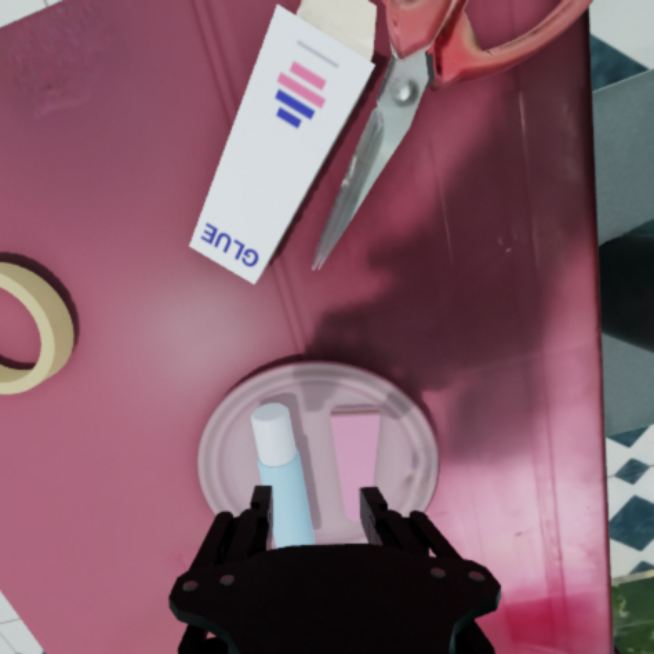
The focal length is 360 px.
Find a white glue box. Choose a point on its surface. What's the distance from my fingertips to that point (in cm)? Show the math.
Where the fingertips would meet: pixel (316, 502), depth ≈ 17.1 cm
White glue box: pixel (284, 160), depth ≈ 15.7 cm
Forward = object depth - fingertip depth = 15.7 - 17.1 = -1.4 cm
Right of the fingertips ≈ -1.5 cm
Down from the fingertips ≈ -15.5 cm
Distance = √(forward² + right² + down²) = √((-1.4)² + (-1.5)² + (-15.5)²) = 15.6 cm
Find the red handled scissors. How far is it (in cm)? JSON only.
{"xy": [420, 71], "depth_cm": 16.0}
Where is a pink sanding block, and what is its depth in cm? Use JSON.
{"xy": [352, 471], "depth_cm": 22.8}
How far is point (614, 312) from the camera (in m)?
0.411
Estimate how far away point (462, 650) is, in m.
0.103
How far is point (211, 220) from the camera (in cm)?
16.6
